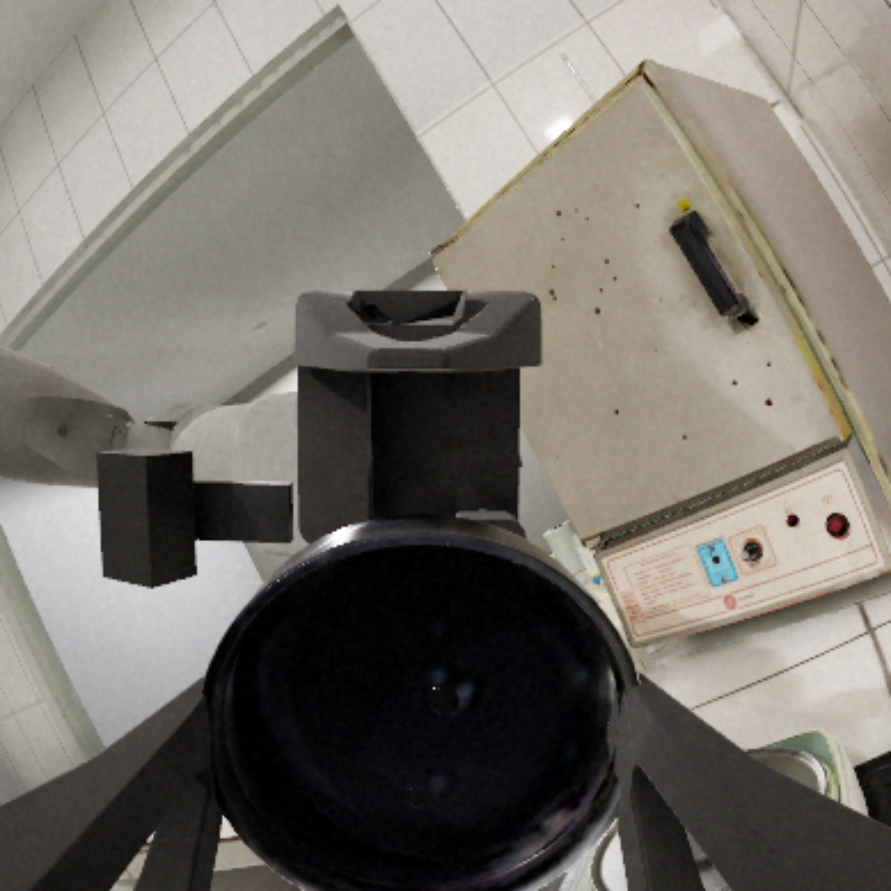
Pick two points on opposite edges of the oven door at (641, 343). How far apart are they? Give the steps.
Actual span ≈ 37.0 cm
Endpoints: (545, 162), (721, 493)
Apparent span = sqrt((721 - 545)^2 + (493 - 162)^2) = 375 px
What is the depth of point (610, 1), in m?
1.155
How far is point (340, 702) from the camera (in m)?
0.112
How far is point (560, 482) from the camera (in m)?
0.817
